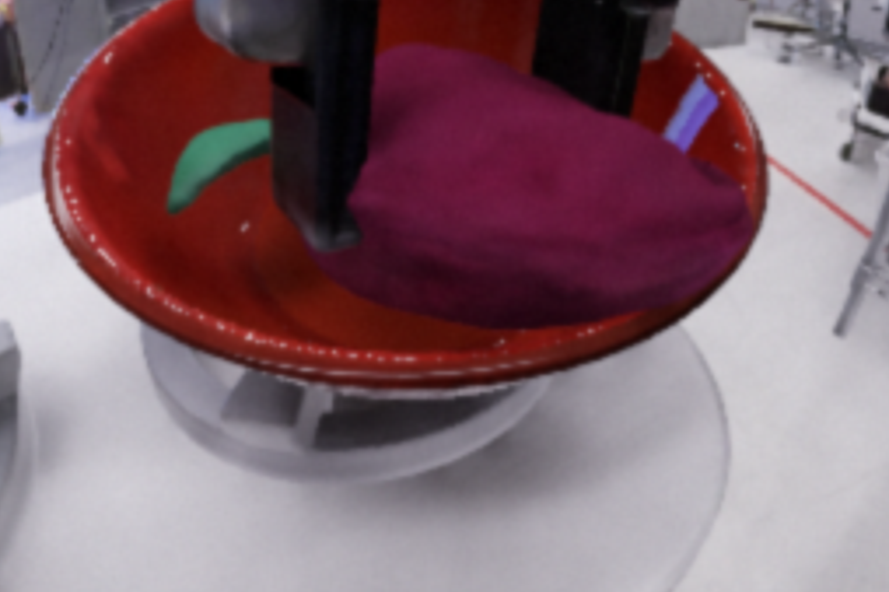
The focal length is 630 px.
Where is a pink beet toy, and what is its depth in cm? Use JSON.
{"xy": [586, 229], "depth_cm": 7.4}
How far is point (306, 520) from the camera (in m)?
0.13
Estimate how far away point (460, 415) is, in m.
0.14
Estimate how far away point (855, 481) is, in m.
0.64
